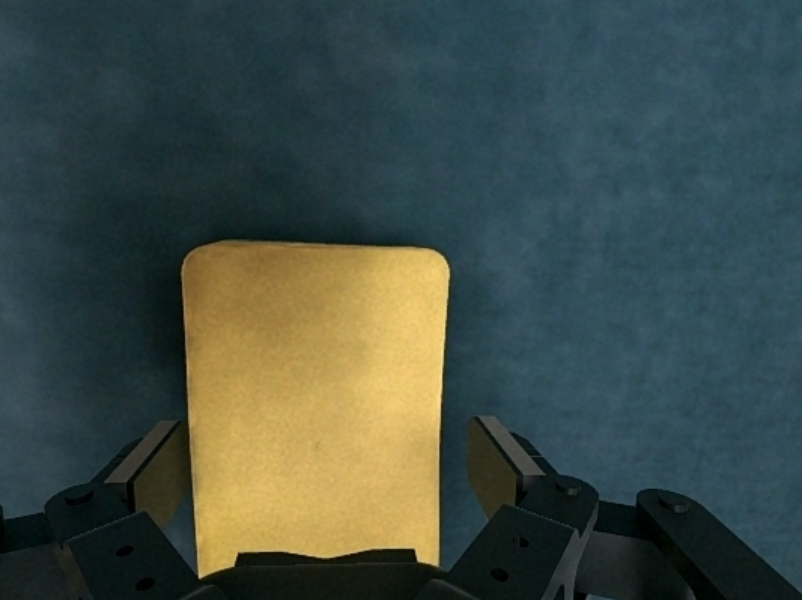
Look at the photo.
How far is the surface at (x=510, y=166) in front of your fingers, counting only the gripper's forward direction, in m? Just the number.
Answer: 0.017
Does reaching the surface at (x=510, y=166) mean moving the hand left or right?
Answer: right
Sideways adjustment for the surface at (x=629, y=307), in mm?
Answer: 106 right
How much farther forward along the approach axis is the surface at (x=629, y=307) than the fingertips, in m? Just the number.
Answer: 0.019
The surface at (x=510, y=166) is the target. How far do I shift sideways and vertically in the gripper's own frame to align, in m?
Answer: 0.060 right / 0.087 up
